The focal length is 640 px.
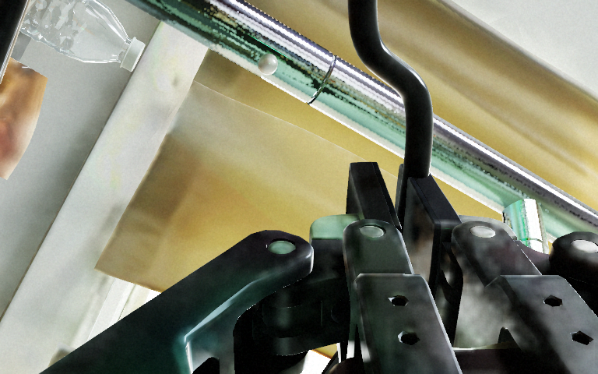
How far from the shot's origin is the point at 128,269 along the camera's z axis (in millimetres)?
1123

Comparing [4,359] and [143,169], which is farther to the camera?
[143,169]

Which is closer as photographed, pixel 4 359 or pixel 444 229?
pixel 444 229

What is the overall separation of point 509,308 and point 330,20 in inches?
50.12

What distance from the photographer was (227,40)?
261 millimetres

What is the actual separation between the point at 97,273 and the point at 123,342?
1.17 m

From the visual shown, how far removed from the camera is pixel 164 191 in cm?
120.0

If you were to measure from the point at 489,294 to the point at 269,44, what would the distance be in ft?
0.59

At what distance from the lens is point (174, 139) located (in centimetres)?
113.7

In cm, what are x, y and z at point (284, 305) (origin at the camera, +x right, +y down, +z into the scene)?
(-0.3, 2.2, 11.7)

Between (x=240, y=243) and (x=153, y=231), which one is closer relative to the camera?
(x=240, y=243)

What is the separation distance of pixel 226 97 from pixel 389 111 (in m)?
1.08

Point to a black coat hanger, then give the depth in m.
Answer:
(364, 41), 0.143 m

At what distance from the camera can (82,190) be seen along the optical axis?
1.23m

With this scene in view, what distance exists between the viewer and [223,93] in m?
1.35

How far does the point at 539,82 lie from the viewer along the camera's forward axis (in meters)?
1.67

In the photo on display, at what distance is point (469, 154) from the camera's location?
0.29m

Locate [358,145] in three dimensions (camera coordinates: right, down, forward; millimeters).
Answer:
(132, -92, 1411)
